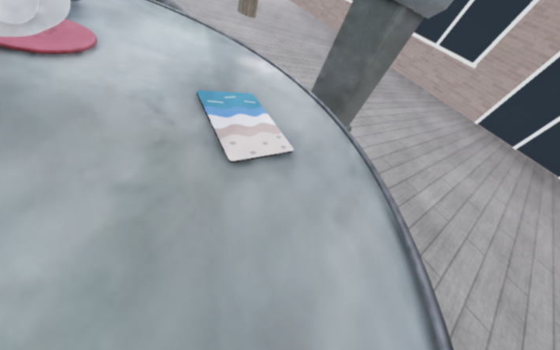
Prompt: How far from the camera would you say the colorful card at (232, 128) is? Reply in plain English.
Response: It's about 8.2 inches away.

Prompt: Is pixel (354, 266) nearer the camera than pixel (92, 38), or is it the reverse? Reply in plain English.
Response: Pixel (354, 266) is closer.

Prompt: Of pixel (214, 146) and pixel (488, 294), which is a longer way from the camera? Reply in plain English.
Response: Pixel (488, 294) is farther.

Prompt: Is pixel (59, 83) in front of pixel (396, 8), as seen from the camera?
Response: Yep.

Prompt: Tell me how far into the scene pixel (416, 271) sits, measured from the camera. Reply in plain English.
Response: That's 6.8 inches.

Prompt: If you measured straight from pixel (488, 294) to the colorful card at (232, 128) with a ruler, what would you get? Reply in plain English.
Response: Somewhere around 68.4 inches.

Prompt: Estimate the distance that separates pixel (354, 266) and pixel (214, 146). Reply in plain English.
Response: That's roughly 6.3 inches.

